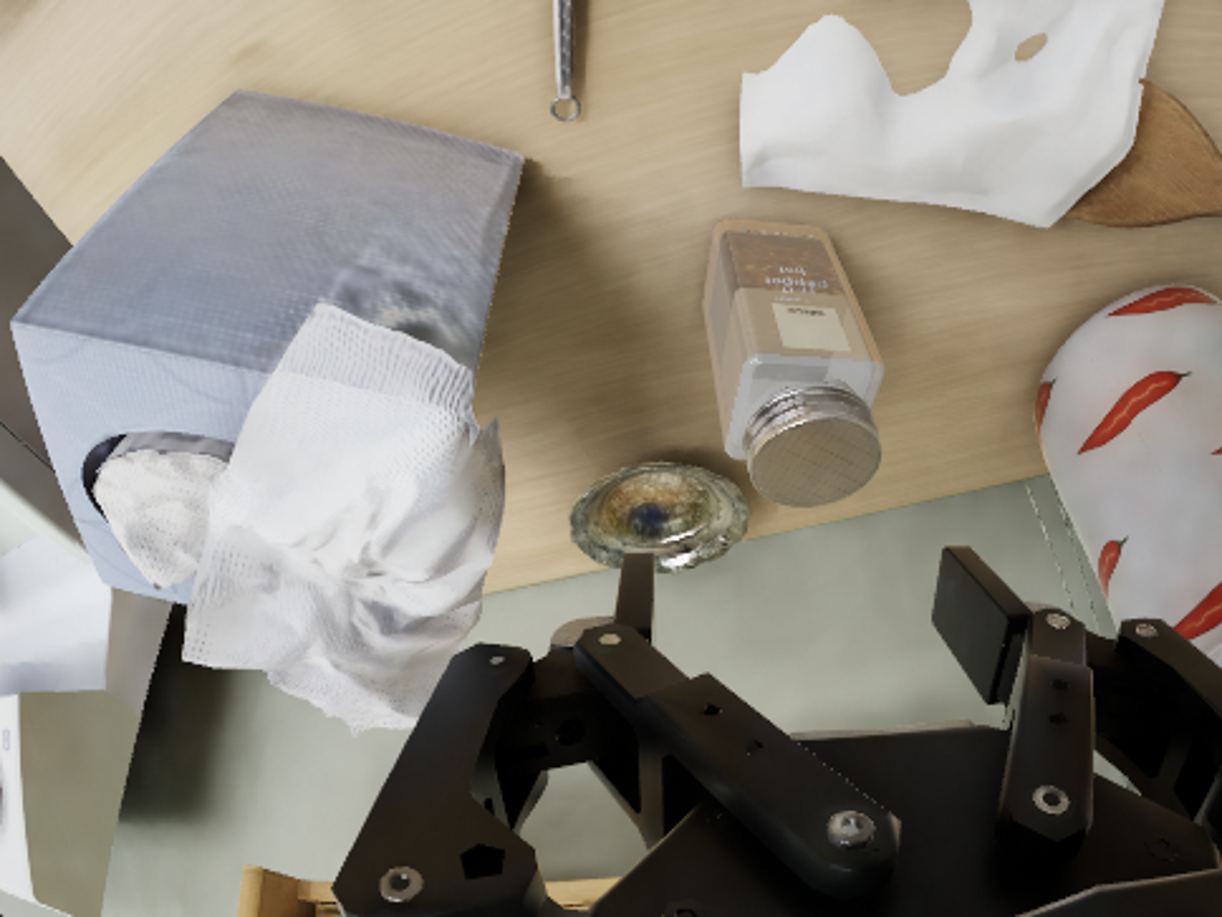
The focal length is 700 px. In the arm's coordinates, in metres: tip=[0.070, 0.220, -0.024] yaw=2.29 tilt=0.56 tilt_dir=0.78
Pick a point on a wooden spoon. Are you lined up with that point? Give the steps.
Wooden spoon: pixel (1187, 188)
Spot straight below the gripper: (772, 454)
Offset right in the picture ~ 0.193 m
Offset up in the picture ~ 0.058 m
Picture right, in the arm's axes = (cos(yaw), sin(yaw)) = (cos(2.29), sin(2.29)) = (-0.659, 0.752)
Picture up, in the arm's axes = (-sin(yaw), cos(yaw)) = (-0.752, -0.659)
Move = offset right * picture right + offset up * picture up = 0.193 * (-0.659, 0.752) + 0.058 * (-0.752, -0.659) = (-0.171, 0.107) m
Target = tip + move = (0.070, 0.220) + (-0.171, 0.107) = (-0.101, 0.327) m
Length of the move = sqrt((-0.171)**2 + 0.107**2) = 0.202 m
Lined up (within 0.02 m)? 0.202 >= 0.02, so no
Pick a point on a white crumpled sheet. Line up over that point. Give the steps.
White crumpled sheet: pixel (1089, 84)
Spot straight below the gripper: (772, 454)
Offset right in the picture ~ 0.124 m
Offset up in the picture ~ 0.093 m
Picture right, in the arm's axes = (cos(yaw), sin(yaw)) = (cos(2.29), sin(2.29)) = (-0.659, 0.752)
Picture up, in the arm's axes = (-sin(yaw), cos(yaw)) = (-0.752, -0.659)
Move = offset right * picture right + offset up * picture up = 0.124 * (-0.659, 0.752) + 0.093 * (-0.752, -0.659) = (-0.152, 0.032) m
Target = tip + move = (0.070, 0.220) + (-0.152, 0.032) = (-0.082, 0.252) m
Length of the move = sqrt((-0.152)**2 + 0.032**2) = 0.155 m
Lined up to begin with (within 0.02 m)? 0.155 >= 0.02, so no
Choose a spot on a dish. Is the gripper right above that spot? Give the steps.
Dish: pixel (690, 519)
Spot straight below the gripper: (772, 454)
Offset right in the picture ~ -0.012 m
Offset up in the picture ~ -0.155 m
Picture right, in the arm's axes = (cos(yaw), sin(yaw)) = (cos(2.29), sin(2.29)) = (-0.659, 0.752)
Picture up, in the arm's axes = (-sin(yaw), cos(yaw)) = (-0.752, -0.659)
Move = offset right * picture right + offset up * picture up = -0.012 * (-0.659, 0.752) + (-0.155) * (-0.752, -0.659) = (0.124, 0.093) m
Target = tip + move = (0.070, 0.220) + (0.124, 0.093) = (0.194, 0.313) m
Length of the move = sqrt(0.124**2 + 0.093**2) = 0.155 m
Lined up (within 0.02 m)? 0.155 >= 0.02, so no
